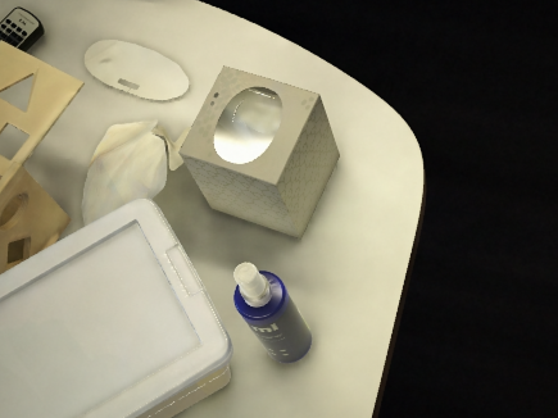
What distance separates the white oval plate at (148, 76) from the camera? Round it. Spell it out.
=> One hundred forty-one centimetres
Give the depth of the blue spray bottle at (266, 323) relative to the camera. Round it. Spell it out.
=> One hundred ten centimetres
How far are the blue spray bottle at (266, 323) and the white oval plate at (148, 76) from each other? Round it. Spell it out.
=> Forty-three centimetres
